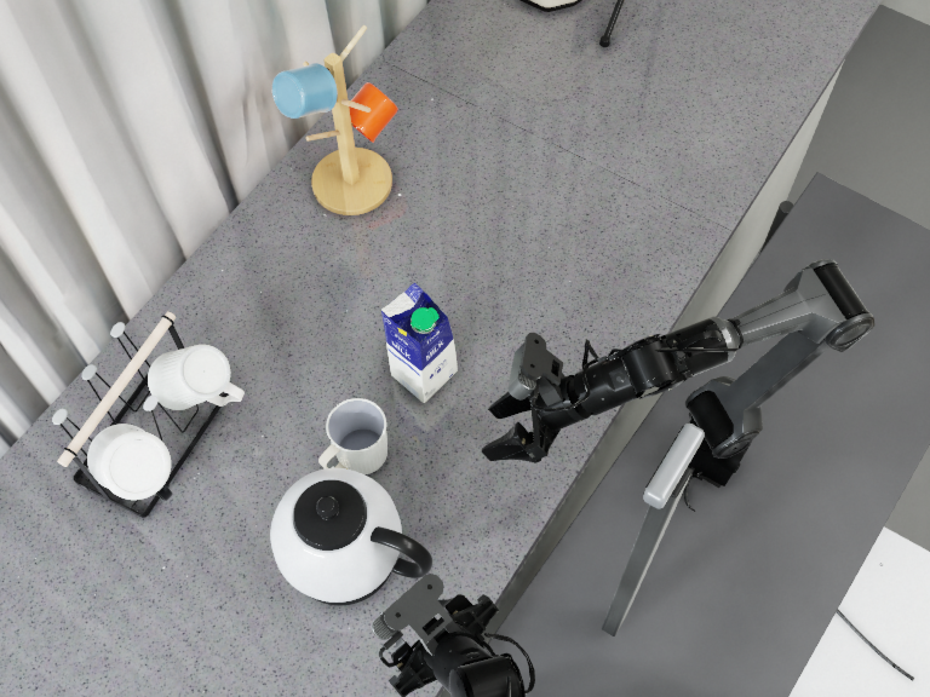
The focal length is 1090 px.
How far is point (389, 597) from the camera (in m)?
1.485
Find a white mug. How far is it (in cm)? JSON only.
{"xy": [130, 458], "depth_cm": 142.6}
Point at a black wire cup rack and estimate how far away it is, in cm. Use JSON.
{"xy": [73, 450], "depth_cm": 140.0}
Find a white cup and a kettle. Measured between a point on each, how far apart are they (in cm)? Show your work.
White cup: pixel (357, 451), depth ~ 148.3 cm
Kettle: pixel (351, 562), depth ~ 136.2 cm
Offset across the image ~ 12.6 cm
Depth offset = 148.3 - 136.2 = 12.1 cm
Straight-line distance = sqrt(offset across the image**2 + depth offset**2) = sqrt(12.6**2 + 12.1**2) = 17.5 cm
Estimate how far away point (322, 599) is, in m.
1.411
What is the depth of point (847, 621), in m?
1.537
